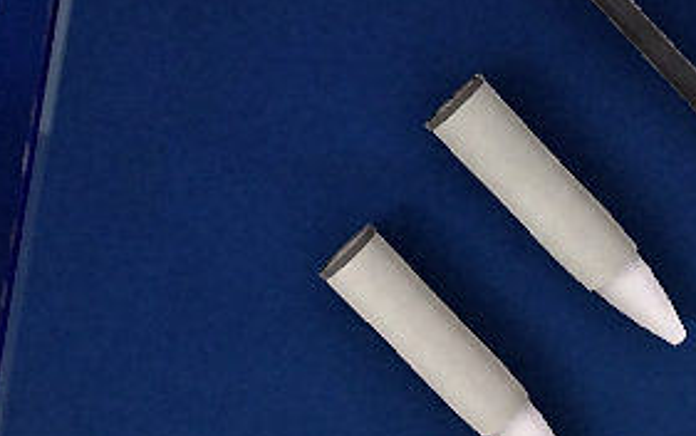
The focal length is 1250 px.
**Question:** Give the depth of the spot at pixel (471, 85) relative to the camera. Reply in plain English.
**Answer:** In camera coordinates, the spot at pixel (471, 85) has a depth of 19.5 centimeters.

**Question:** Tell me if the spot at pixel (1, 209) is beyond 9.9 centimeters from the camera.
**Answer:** yes

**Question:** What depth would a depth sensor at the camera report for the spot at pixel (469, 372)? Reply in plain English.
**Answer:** The spot at pixel (469, 372) sits 19.7 centimeters from the camera.

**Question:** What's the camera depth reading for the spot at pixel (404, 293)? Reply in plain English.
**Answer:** The spot at pixel (404, 293) sits 19.6 centimeters from the camera.

